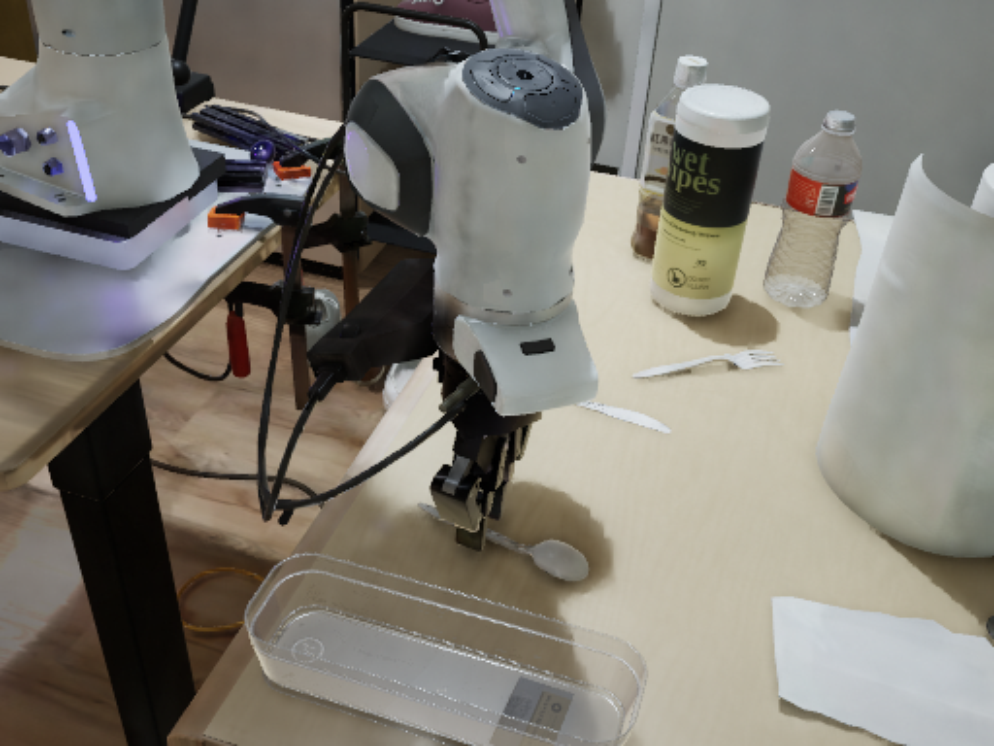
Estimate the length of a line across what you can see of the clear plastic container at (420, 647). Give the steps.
True size ≈ 26.0 cm
Edges: (246, 609), (636, 720)
Size in pixels = √((636 − 246)² + (720 − 609)²) = 405 px
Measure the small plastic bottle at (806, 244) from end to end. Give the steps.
True size ≈ 18.3 cm
Edges: (790, 306), (835, 132)
Size in pixels = √((835 − 790)² + (306 − 132)²) = 180 px
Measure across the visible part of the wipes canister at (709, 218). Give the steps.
True size ≈ 8.5 cm
Edges: (660, 211), (747, 225)
Size in pixels = √((747 − 660)² + (225 − 211)²) = 88 px
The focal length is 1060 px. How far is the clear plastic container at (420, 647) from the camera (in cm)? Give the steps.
Distance = focal length × true size / size in pixels = 1060 × 26.0 / 405 = 68.0 cm
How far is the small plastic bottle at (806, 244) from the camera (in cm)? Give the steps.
Distance = focal length × true size / size in pixels = 1060 × 18.3 / 180 = 107.8 cm
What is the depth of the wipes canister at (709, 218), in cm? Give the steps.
Distance = focal length × true size / size in pixels = 1060 × 8.5 / 88 = 102.4 cm
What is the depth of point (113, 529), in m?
1.05
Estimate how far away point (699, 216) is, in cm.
101.1
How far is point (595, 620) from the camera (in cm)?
75.1
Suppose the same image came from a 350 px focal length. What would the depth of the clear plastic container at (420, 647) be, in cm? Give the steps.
Distance = focal length × true size / size in pixels = 350 × 26.0 / 405 = 22.5 cm
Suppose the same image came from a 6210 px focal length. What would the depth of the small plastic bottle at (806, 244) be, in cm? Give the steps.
Distance = focal length × true size / size in pixels = 6210 × 18.3 / 180 = 631.4 cm
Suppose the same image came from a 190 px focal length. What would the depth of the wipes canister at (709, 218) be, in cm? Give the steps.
Distance = focal length × true size / size in pixels = 190 × 8.5 / 88 = 18.4 cm
